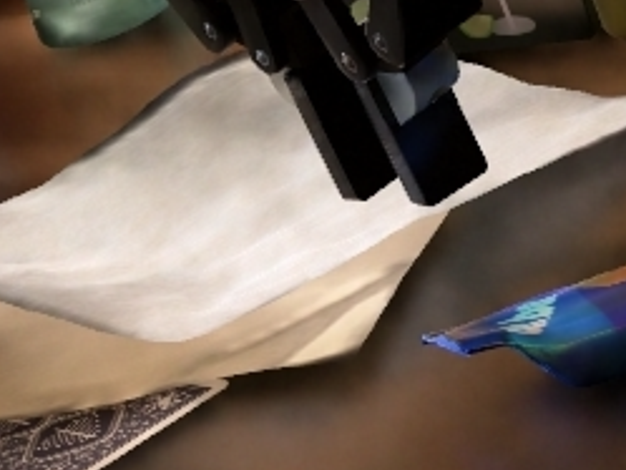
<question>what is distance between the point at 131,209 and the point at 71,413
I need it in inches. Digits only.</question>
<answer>4.2</answer>
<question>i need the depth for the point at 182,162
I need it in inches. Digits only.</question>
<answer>45.2</answer>
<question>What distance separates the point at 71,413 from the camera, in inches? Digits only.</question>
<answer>40.9</answer>
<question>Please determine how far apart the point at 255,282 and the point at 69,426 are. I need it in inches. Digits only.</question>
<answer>2.3</answer>
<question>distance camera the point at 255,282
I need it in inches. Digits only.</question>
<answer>40.9</answer>
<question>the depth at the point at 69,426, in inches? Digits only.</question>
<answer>40.6</answer>
